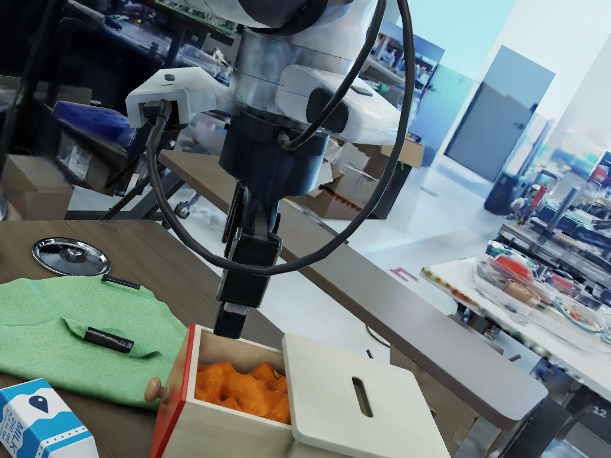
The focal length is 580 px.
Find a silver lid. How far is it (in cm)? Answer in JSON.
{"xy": [56, 252], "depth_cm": 75.1}
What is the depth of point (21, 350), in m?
0.561
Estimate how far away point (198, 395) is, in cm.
51.0
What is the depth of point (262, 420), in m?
0.474
